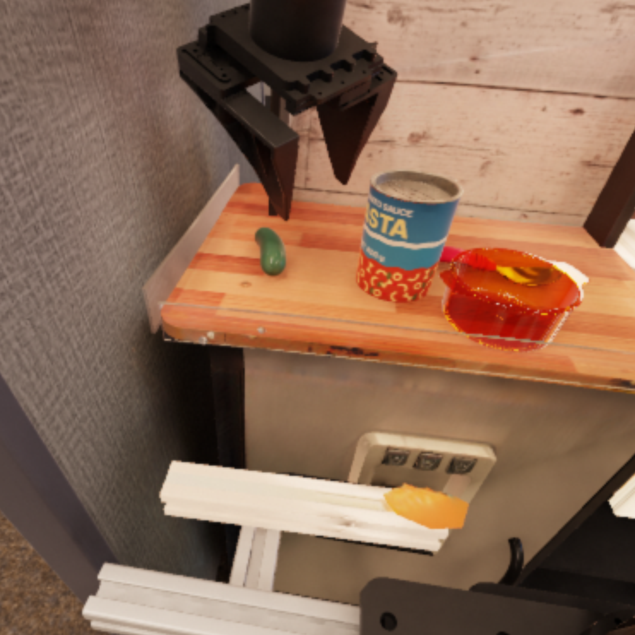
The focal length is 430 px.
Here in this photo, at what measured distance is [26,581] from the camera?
583 mm

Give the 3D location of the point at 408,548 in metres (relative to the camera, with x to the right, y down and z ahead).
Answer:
(0.042, 0.114, 0.202)

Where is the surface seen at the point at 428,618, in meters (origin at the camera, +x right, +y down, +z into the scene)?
(0.039, 0.108, 0.146)

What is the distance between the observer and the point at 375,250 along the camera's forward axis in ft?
1.068

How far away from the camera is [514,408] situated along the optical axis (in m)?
0.338

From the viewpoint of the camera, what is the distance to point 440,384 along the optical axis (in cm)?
32.9

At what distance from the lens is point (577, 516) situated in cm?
41.4

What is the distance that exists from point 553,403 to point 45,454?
0.345 meters

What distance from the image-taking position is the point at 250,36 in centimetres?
27.8

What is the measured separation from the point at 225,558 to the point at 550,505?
0.494 meters

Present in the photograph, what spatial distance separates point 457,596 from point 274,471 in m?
0.284

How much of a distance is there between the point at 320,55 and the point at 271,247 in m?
0.133

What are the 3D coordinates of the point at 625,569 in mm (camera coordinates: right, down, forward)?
(366, 307, 521)

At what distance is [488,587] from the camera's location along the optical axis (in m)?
0.171

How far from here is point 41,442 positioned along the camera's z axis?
21.2cm

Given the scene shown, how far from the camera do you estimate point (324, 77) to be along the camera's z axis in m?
0.276
